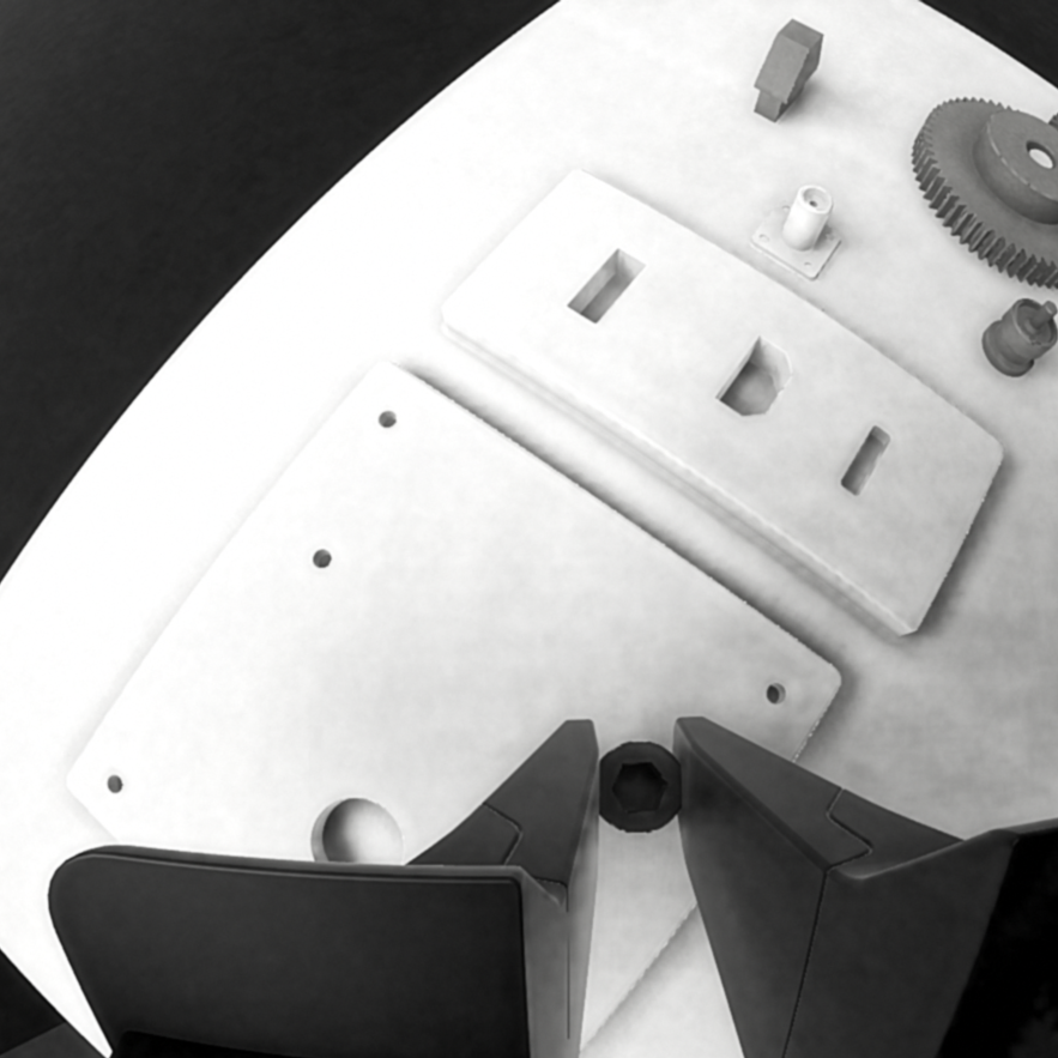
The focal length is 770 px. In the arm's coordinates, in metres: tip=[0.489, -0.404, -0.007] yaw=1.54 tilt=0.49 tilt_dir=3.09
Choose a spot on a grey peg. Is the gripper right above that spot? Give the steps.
Grey peg: pixel (800, 52)
Spot straight below the gripper: (610, 752)
Error right in the picture ≈ 0.053 m
Error up in the picture ≈ 0.160 m
Picture right, in the arm's axes = (cos(yaw), sin(yaw)) = (cos(1.54), sin(1.54)) = (0.031, 1.000)
Picture up, in the arm's axes = (-sin(yaw), cos(yaw)) = (-1.000, 0.031)
Move = error right × picture right + error up × picture up = 0.053 × (0.031, 1.000) + 0.160 × (-1.000, 0.031) = (-0.158, 0.058) m
New position = tip + move = (0.489, -0.404) + (-0.158, 0.058) = (0.331, -0.346) m
Distance to move = √((-0.158)² + 0.058²) = 0.168 m
Lined up (within 0.02 m)? 0.168 ≥ 0.02, so no
